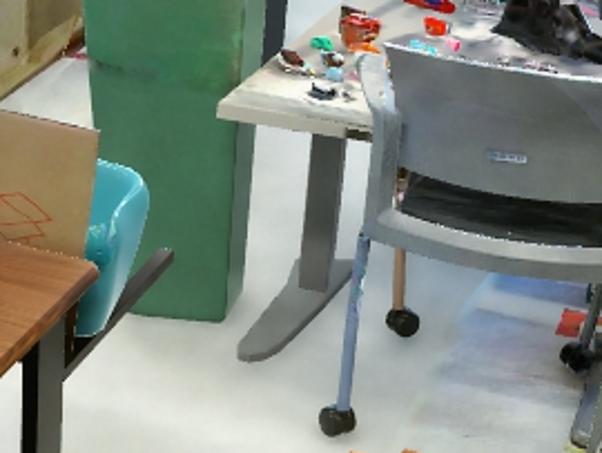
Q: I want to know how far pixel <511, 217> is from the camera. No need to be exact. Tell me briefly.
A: About 3.0 meters from the camera.
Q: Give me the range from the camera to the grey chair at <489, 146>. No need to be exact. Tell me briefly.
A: Somewhere near 2.9 meters.
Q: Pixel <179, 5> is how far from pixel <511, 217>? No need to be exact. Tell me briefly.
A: Looks like 0.7 meters.
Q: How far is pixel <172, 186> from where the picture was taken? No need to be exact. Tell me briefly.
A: Close to 3.3 meters.
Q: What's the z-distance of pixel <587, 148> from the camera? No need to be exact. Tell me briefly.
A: It's 2.9 meters away.
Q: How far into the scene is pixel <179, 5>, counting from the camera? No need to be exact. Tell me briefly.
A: It's about 3.1 meters away.
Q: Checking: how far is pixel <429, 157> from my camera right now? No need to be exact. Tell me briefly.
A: 3.0 meters from the camera.
